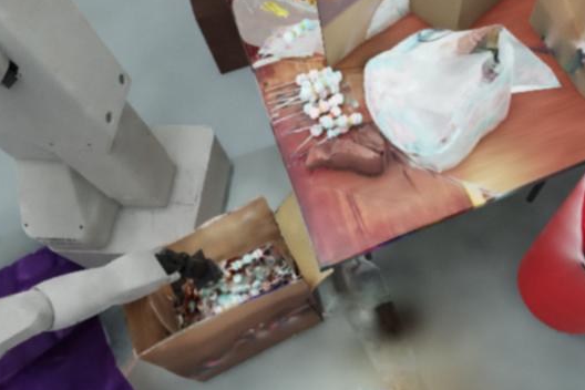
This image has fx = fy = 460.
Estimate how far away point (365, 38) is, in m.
1.254
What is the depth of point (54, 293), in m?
0.901
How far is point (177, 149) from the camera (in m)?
1.612
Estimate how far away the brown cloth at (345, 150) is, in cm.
110.2
